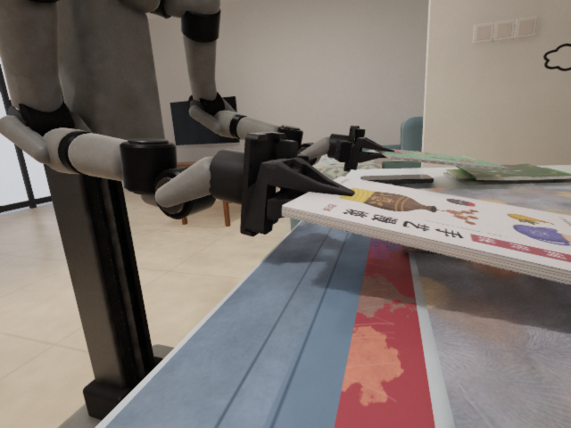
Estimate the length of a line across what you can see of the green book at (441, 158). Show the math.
Real size: about 24.4 cm
Endpoints: (379, 152), (500, 165)
Size in the image = sqrt((500 - 379)^2 + (165 - 152)^2) = 122 px
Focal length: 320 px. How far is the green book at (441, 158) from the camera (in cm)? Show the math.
Depth = focal length * real size / size in the image = 320 * 24.4 / 122 = 64.0 cm
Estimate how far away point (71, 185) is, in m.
0.68
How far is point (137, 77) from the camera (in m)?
0.63
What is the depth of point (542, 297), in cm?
24.6
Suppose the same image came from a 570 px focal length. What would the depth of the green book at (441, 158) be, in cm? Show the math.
Depth = focal length * real size / size in the image = 570 * 24.4 / 122 = 114.0 cm
